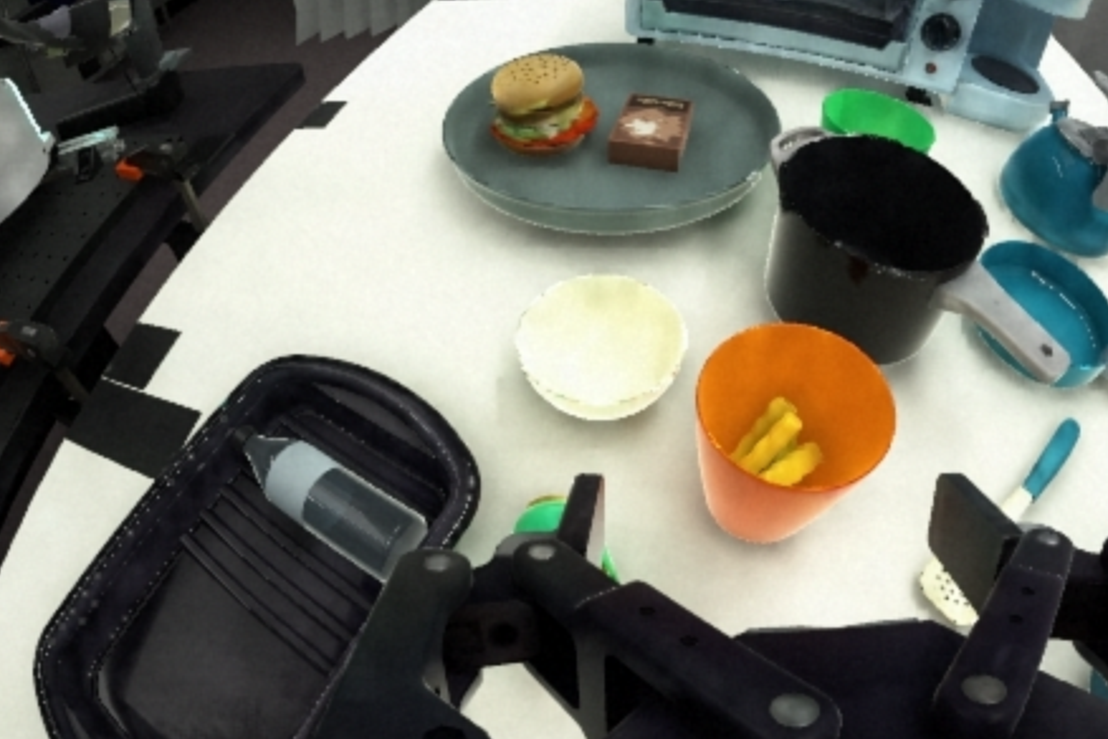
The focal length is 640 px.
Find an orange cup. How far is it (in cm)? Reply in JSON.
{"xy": [734, 398], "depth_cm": 28.0}
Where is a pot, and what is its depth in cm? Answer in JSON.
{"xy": [843, 231], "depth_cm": 40.1}
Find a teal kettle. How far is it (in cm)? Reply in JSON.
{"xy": [1038, 173], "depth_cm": 42.3}
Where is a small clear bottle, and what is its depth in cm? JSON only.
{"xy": [355, 502], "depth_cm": 24.1}
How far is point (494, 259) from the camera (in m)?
0.391
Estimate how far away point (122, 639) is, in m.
0.212
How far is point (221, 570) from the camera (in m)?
0.243
